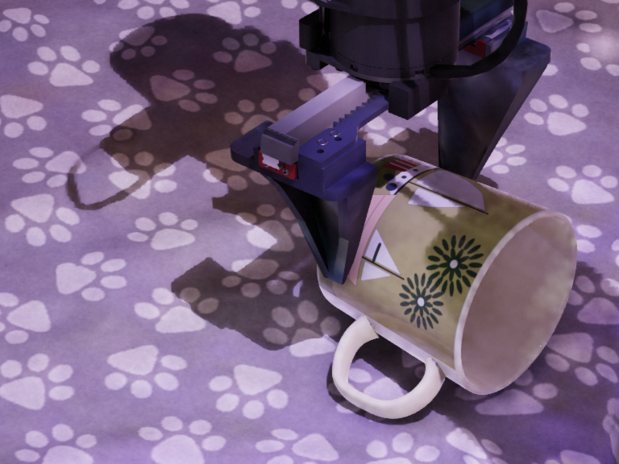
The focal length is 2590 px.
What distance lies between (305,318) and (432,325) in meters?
0.092

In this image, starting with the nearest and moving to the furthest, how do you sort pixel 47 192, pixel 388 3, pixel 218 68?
1. pixel 388 3
2. pixel 47 192
3. pixel 218 68

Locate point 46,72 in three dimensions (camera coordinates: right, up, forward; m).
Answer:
(-0.135, 0.082, 1.336)

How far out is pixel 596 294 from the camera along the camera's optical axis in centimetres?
123.5

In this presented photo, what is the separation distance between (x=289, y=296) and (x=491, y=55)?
179 millimetres

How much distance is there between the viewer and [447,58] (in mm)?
1114

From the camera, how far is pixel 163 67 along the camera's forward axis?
135.0cm

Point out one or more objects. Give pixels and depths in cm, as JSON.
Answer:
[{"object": "coffee cup", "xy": [482, 304], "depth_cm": 120.0}]

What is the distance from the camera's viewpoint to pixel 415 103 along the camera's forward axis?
1.107 metres

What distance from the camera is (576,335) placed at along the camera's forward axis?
1.212 metres

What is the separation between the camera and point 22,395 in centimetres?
114.7

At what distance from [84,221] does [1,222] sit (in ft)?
0.130

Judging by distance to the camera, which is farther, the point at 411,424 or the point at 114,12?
the point at 114,12

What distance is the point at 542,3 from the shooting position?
4.676ft

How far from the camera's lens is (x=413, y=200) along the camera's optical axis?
3.757 ft

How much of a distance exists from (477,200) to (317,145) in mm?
93

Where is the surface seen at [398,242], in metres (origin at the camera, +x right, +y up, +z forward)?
(0.039, -0.005, 1.137)

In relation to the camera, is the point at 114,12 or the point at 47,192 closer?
the point at 47,192
